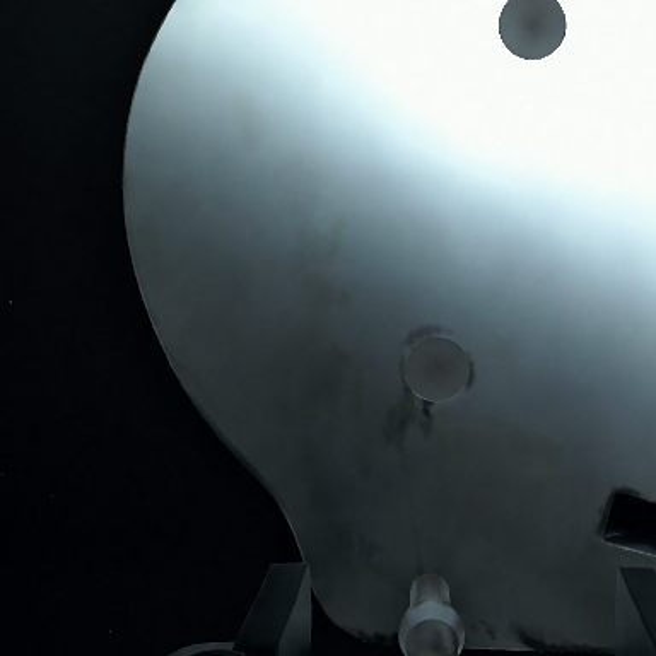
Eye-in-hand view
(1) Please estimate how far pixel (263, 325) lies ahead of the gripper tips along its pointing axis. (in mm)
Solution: 13 millimeters.
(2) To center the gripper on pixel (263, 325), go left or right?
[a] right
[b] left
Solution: [b]
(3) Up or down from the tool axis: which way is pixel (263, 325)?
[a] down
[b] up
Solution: [b]
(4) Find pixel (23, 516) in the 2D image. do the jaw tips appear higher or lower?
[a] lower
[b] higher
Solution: [a]
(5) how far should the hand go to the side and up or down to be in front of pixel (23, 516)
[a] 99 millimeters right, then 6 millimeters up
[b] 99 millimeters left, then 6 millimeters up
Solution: [b]
